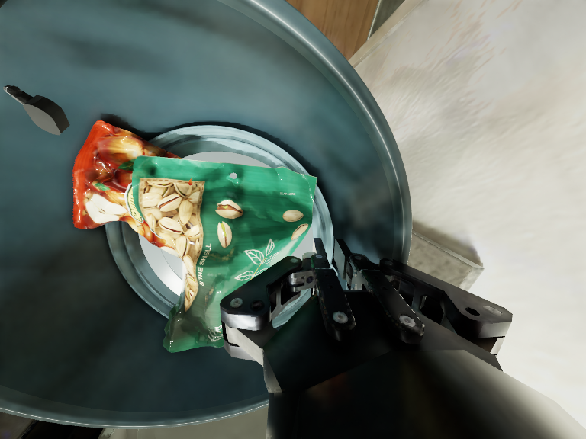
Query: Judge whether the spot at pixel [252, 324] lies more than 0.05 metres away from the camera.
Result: Yes
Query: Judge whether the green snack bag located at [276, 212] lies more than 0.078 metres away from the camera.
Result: Yes
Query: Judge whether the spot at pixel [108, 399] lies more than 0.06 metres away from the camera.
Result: Yes
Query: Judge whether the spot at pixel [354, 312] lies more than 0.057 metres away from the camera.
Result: Yes
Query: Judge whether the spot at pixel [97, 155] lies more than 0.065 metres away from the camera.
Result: Yes
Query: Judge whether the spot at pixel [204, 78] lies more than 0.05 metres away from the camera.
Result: Yes
